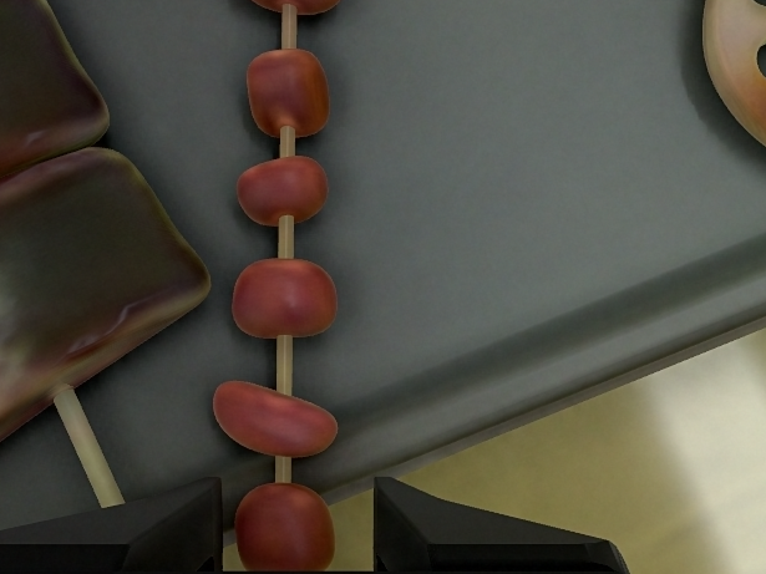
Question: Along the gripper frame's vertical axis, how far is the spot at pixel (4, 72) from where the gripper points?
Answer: Move 6.3 centimetres up.

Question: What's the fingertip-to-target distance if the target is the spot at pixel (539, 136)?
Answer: 7.5 centimetres away.

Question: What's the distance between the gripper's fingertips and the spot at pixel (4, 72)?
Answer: 8.5 centimetres, roughly.

